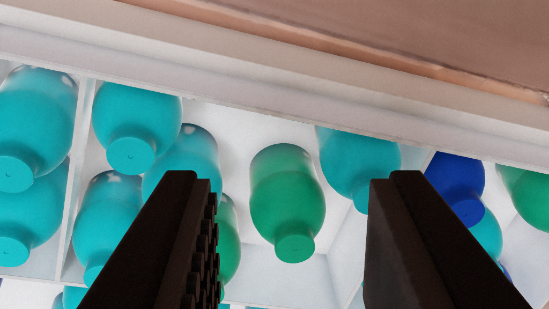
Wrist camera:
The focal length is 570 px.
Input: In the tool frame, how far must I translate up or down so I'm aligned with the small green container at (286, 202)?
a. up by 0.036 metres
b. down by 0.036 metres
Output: b
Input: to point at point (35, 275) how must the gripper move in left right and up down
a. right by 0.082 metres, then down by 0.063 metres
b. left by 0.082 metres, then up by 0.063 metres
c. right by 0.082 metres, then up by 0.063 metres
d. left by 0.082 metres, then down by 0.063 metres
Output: d
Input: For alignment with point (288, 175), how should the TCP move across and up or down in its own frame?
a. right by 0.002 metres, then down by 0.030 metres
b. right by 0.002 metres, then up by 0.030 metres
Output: a
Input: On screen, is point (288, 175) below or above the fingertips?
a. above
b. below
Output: a
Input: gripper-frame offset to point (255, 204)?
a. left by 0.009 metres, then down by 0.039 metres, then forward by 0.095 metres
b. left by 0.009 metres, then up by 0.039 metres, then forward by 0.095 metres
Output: a
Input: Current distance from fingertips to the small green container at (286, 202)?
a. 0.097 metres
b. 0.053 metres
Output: a
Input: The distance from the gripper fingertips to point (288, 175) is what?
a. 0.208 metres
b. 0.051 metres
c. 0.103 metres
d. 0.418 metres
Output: c
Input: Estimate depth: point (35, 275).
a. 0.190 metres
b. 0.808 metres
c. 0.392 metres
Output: a
